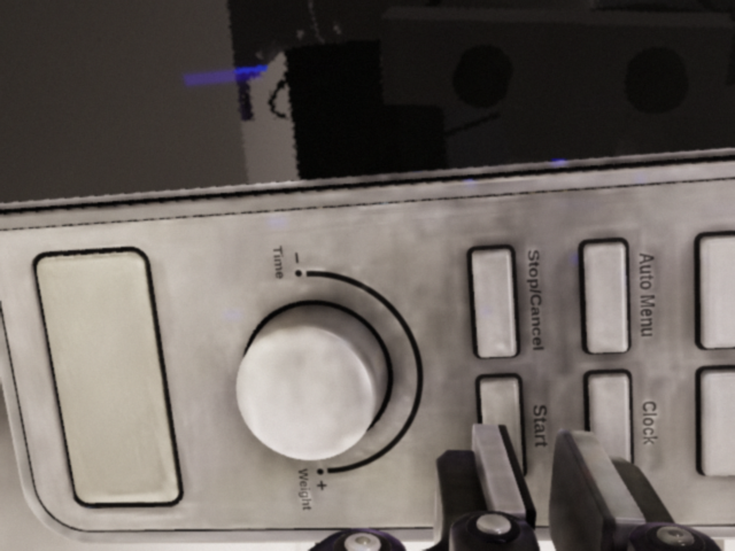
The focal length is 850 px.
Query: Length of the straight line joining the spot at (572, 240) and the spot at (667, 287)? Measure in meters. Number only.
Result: 0.021
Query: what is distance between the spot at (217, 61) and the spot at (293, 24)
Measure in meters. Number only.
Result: 0.017
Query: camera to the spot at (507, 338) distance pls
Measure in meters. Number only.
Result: 0.172
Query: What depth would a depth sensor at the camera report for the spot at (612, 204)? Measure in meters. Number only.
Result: 0.165
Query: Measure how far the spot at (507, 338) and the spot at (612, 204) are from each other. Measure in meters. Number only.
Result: 0.033
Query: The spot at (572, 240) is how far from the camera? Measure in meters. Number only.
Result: 0.168
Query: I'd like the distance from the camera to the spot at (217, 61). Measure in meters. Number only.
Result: 0.170
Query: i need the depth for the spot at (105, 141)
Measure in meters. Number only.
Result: 0.177
